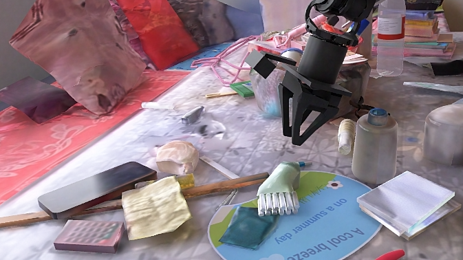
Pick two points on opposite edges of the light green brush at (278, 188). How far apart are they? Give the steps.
Real size ≈ 5.6 cm
Opposite edges: (258, 188), (297, 189)
Apparent size = √((297 − 258)² + (189 − 188)²) = 39 px
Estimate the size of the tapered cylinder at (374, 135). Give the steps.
Real size ≈ 10.6 cm
Opposite edges: (373, 183), (376, 108)
Apparent size = √((376 − 373)² + (183 − 108)²) = 75 px
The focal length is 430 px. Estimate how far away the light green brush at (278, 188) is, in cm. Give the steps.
Distance from the camera = focal length × real size ÷ apparent size = 430 × 5.6 ÷ 39 = 61.7 cm
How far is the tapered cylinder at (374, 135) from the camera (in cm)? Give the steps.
Distance from the camera = focal length × real size ÷ apparent size = 430 × 10.6 ÷ 75 = 60.8 cm
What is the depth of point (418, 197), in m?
0.525
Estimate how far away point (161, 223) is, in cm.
53.1
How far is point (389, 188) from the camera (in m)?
0.548
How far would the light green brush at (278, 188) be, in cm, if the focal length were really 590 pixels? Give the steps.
Distance from the camera = focal length × real size ÷ apparent size = 590 × 5.6 ÷ 39 = 84.7 cm
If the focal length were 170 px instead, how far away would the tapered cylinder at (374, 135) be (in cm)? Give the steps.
Distance from the camera = focal length × real size ÷ apparent size = 170 × 10.6 ÷ 75 = 24.0 cm
